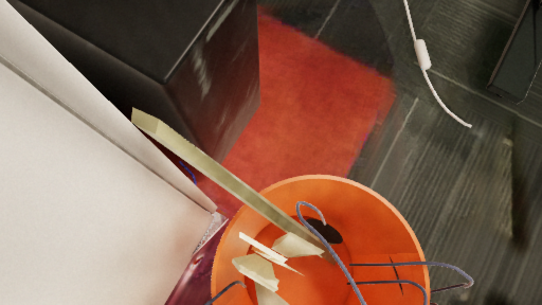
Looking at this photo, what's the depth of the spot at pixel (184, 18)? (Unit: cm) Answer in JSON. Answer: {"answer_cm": 48.3}
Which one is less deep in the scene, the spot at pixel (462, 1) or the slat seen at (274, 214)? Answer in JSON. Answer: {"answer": "slat seen at (274, 214)"}
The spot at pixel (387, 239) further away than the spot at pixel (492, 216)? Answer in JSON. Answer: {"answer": false}
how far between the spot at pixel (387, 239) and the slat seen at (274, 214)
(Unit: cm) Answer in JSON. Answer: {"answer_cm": 21.5}
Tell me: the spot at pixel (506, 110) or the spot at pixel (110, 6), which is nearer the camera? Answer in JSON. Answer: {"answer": "spot at pixel (110, 6)"}
